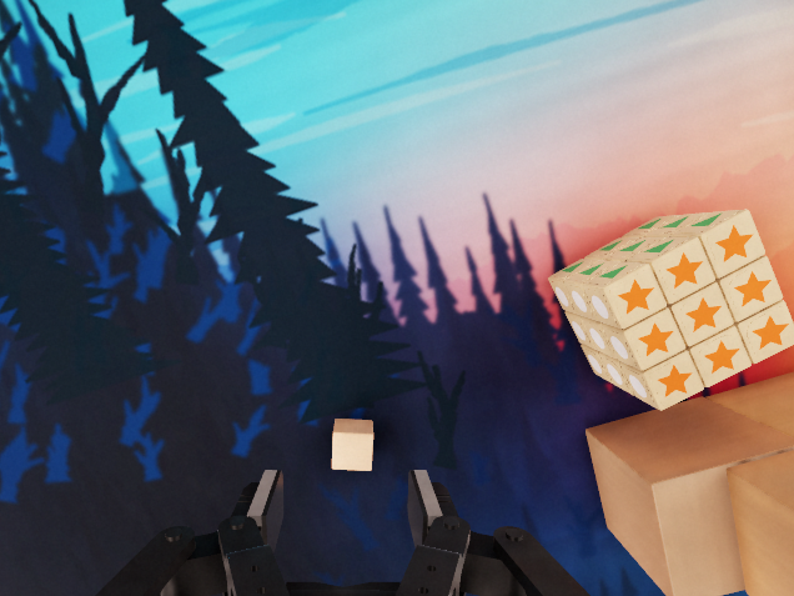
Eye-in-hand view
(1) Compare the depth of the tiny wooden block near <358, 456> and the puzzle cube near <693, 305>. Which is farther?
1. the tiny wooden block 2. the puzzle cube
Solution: 1. the tiny wooden block
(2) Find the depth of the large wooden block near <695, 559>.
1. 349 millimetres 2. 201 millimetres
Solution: 2. 201 millimetres
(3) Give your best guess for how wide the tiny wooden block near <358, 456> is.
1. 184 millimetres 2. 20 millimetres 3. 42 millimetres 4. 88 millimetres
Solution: 2. 20 millimetres
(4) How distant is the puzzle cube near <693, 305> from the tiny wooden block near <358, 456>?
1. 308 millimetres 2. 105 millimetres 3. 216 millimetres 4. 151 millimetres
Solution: 4. 151 millimetres
